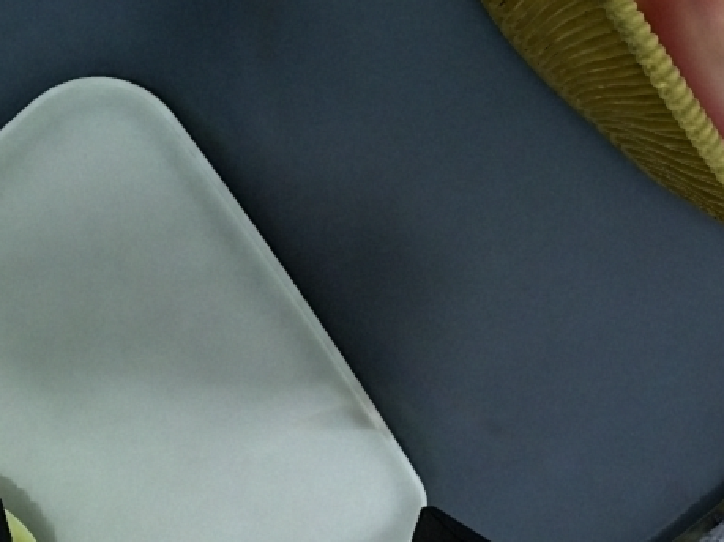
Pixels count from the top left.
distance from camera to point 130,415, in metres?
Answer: Roughly 0.186 m from the viewpoint.
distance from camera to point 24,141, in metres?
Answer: Roughly 0.157 m from the viewpoint.
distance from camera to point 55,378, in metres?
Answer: Roughly 0.177 m from the viewpoint.
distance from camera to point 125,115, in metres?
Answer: Roughly 0.166 m from the viewpoint.
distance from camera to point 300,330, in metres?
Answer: Roughly 0.193 m from the viewpoint.
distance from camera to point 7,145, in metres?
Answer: Roughly 0.153 m from the viewpoint.
